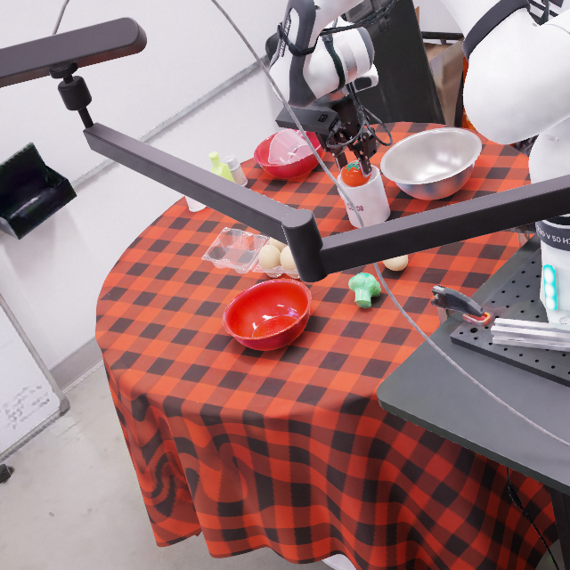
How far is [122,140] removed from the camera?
1.02m

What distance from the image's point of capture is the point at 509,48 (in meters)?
1.15

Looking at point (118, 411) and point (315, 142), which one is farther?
point (315, 142)

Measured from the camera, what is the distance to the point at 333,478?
1687 millimetres

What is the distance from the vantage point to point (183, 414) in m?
1.73

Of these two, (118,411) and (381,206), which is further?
(118,411)

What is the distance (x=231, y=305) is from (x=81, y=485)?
1160 mm

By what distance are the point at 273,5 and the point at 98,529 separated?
5.521ft

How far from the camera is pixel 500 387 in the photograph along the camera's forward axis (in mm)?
1362

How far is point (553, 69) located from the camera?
1.14m

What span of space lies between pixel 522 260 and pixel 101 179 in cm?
172.3

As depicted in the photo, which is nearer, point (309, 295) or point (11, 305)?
point (309, 295)

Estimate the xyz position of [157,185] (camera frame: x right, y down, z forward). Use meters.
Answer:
(-0.393, -0.306, 3.141)

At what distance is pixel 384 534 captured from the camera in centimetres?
174.9

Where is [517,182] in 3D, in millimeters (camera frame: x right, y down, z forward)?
(448, -199, 1970)

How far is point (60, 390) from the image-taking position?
9.868 ft

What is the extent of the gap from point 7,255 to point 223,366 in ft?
4.28

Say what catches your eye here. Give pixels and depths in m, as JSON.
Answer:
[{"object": "clear plastic egg carton", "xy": [230, 252], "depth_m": 2.032}, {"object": "silver metal bowl", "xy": [422, 158], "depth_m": 2.082}, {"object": "red bowl", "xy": [280, 311], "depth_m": 1.853}]
